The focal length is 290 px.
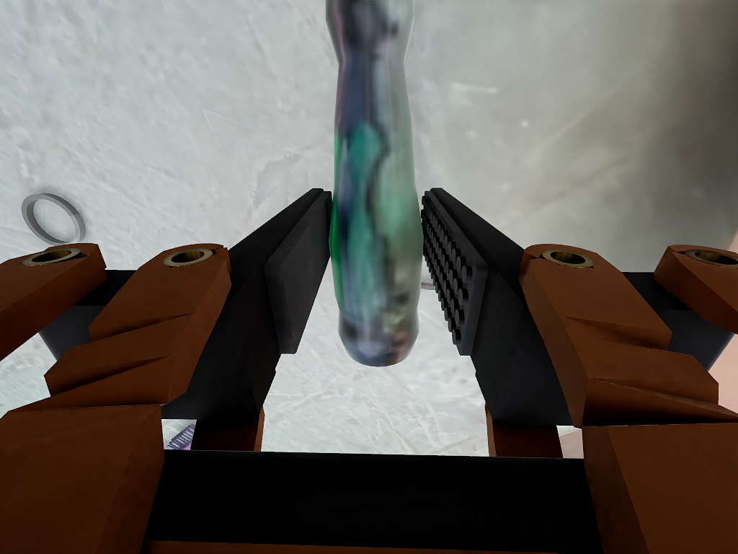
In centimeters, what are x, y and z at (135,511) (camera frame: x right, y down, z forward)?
(-1.2, 1.3, 1.6)

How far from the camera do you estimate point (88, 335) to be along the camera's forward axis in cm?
4.0

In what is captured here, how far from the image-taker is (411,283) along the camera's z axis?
97 millimetres

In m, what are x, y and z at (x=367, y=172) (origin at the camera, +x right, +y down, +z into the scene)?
(-0.001, -0.029, 0.082)

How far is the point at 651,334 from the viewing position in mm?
26

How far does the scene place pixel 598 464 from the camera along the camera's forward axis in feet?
0.06

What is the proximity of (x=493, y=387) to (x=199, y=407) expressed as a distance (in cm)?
4.7

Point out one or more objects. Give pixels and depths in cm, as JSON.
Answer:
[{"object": "grey ring", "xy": [77, 218], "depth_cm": 16.1}, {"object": "green handled screwdriver", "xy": [379, 126], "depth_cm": 7.8}]

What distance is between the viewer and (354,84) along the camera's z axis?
0.249ft

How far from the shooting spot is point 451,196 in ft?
0.30

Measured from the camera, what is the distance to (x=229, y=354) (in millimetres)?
42

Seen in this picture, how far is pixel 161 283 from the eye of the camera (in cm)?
3.4

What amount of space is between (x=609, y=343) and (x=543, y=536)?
0.01m

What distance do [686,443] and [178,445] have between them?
0.30m

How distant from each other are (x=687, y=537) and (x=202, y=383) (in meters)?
0.05

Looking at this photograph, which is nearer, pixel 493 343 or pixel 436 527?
pixel 436 527

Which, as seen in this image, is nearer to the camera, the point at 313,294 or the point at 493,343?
the point at 493,343

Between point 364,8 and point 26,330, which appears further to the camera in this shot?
point 364,8
